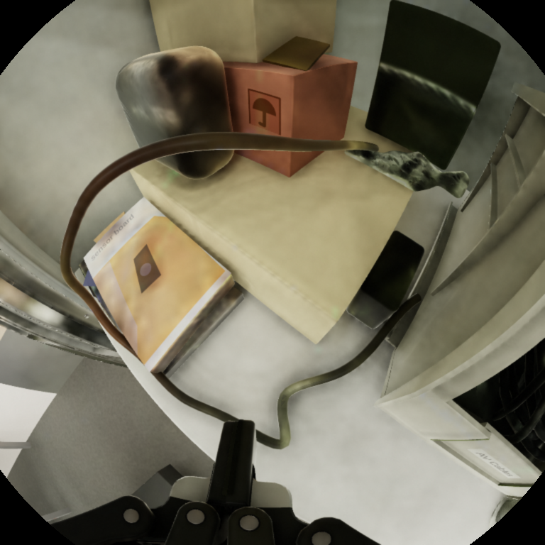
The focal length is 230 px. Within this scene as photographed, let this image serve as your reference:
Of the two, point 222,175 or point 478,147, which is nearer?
point 222,175

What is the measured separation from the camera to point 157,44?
0.114 m

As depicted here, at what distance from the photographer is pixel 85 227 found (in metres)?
0.178

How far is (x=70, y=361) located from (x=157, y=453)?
2.446 feet

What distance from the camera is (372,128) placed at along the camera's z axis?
179mm

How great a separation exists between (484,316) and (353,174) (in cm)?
12.6

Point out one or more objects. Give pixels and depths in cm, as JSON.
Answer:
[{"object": "cord", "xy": [113, 172], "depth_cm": 6.9}, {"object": "small orange printed box", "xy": [155, 284], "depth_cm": 14.8}, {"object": "dark rectangular slab", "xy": [438, 93], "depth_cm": 11.0}, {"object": "crumpled wrapper", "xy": [394, 162], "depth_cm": 14.7}]

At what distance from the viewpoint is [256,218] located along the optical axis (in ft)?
0.430

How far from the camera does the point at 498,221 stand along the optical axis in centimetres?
7.5

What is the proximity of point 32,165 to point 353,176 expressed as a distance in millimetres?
256

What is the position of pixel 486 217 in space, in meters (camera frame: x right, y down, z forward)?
(0.154, -0.040, 0.113)

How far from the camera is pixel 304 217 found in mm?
131

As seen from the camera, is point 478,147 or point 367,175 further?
point 478,147

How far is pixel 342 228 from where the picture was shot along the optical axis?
4.99 inches

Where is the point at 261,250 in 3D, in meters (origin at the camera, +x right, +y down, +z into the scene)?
(-0.006, -0.012, 0.121)

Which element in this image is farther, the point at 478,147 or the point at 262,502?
the point at 478,147

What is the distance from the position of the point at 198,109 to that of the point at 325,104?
81 mm

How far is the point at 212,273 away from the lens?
15.2 centimetres
